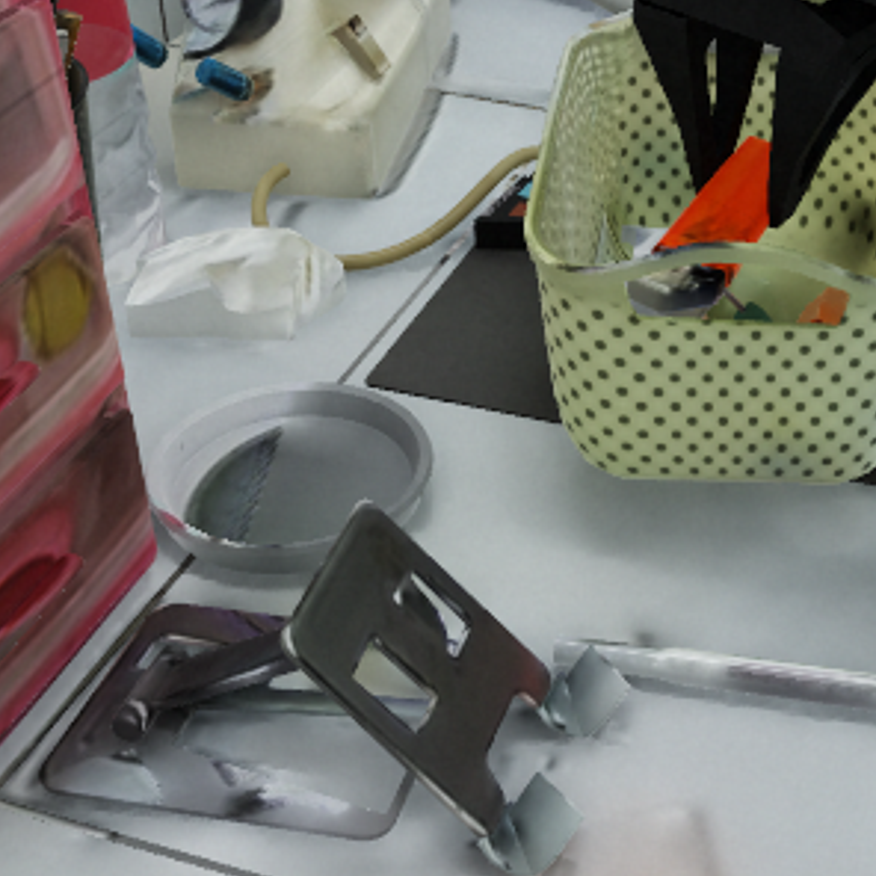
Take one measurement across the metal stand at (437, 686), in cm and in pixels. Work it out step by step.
Physical span ≈ 13.1 cm
Opposite edges: (133, 633), (608, 717)
Apparent span = √((608 − 133)² + (717 − 633)²) = 482 px
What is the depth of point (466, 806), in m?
0.411
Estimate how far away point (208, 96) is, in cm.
67.3
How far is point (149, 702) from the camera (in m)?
0.444
